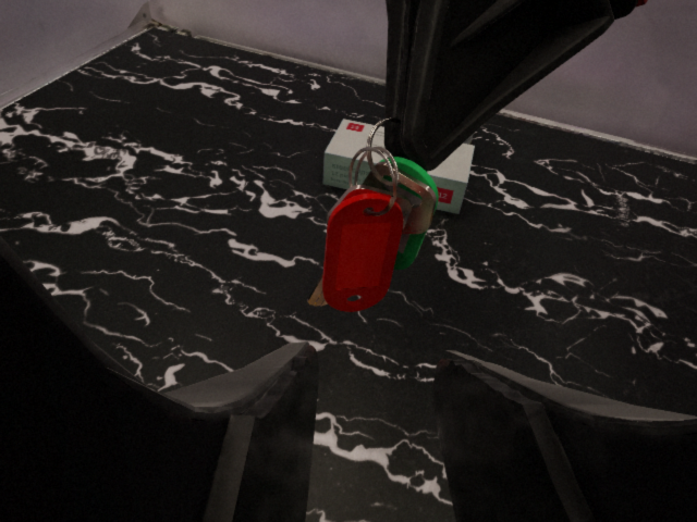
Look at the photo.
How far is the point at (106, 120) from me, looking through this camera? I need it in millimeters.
489 millimetres
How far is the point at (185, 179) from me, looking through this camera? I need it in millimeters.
434 millimetres
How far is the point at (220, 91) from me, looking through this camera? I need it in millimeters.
543 millimetres
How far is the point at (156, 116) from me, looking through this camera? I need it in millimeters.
500 millimetres
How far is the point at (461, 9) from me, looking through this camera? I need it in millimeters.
153 millimetres
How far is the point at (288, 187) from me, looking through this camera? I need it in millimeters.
437 millimetres
